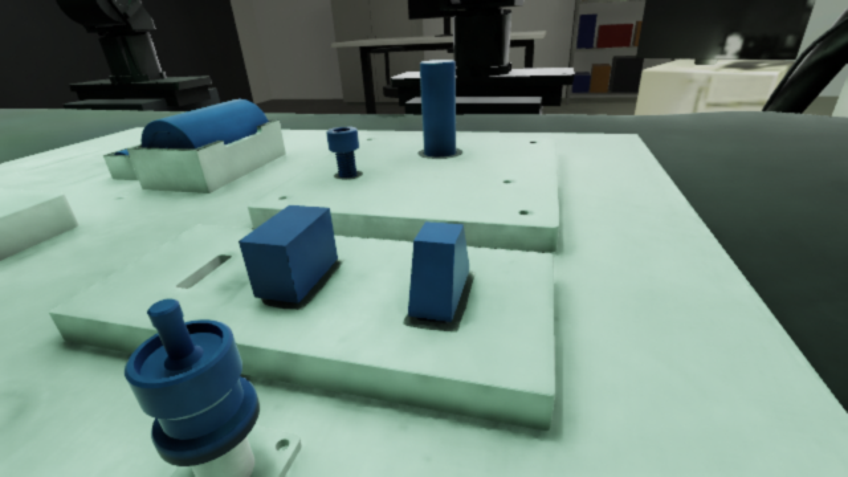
The maximum extent of the blue peg located at (440, 101) is roughly 4 centimetres.
